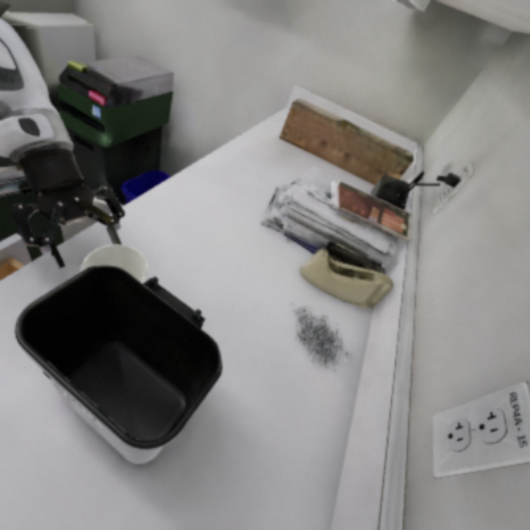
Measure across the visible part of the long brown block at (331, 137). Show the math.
Actual size ~ 45.8 cm
Edge pixels: (287, 116), (403, 173)
Size in the image = sqrt((403 - 287)**2 + (173 - 116)**2) = 129 px
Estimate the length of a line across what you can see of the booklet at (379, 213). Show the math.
Actual size ~ 19.9 cm
Edge pixels: (338, 193), (410, 228)
Size in the image = sqrt((410 - 338)**2 + (228 - 193)**2) = 80 px
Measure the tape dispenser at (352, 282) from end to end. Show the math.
Actual size ~ 18.4 cm
Edge pixels: (305, 262), (385, 297)
Size in the image = sqrt((385 - 305)**2 + (297 - 262)**2) = 87 px
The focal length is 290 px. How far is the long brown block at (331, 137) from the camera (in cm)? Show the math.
Distance from the camera = focal length * actual size / size in the image = 290 * 45.8 / 129 = 103.0 cm
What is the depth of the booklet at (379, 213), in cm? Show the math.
Distance from the camera = focal length * actual size / size in the image = 290 * 19.9 / 80 = 72.1 cm
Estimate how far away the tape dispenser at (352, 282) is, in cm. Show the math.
Distance from the camera = focal length * actual size / size in the image = 290 * 18.4 / 87 = 61.3 cm
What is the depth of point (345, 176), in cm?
107.3
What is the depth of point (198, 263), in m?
0.609
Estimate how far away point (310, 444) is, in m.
0.435
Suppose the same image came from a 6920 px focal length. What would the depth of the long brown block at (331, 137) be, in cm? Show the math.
Distance from the camera = focal length * actual size / size in the image = 6920 * 45.8 / 129 = 2456.9 cm
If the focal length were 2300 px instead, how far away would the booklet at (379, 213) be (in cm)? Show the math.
Distance from the camera = focal length * actual size / size in the image = 2300 * 19.9 / 80 = 572.1 cm
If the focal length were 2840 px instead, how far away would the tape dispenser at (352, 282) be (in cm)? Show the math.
Distance from the camera = focal length * actual size / size in the image = 2840 * 18.4 / 87 = 600.6 cm
